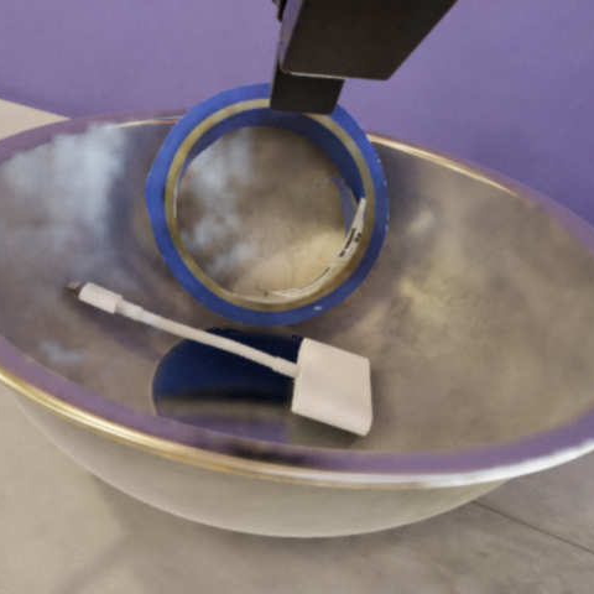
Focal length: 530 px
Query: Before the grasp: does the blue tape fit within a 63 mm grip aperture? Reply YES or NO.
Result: NO
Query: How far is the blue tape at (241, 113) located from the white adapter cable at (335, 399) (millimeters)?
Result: 114
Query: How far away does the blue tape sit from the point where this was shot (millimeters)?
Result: 208
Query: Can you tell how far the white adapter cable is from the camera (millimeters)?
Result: 181
